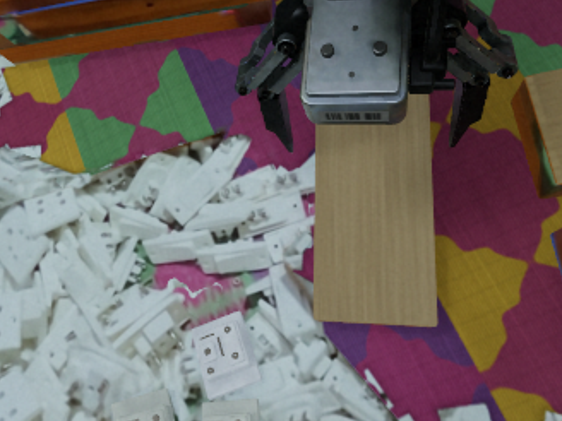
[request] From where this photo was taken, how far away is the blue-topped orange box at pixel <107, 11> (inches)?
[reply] 16.1 inches
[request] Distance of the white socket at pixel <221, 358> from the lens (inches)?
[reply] 14.5 inches
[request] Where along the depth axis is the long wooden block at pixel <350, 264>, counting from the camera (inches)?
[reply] 14.2 inches
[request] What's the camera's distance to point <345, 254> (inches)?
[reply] 14.3 inches
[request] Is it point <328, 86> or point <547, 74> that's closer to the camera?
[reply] Point <328, 86>
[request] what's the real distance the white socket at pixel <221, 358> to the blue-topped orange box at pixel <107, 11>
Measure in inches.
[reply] 11.2 inches
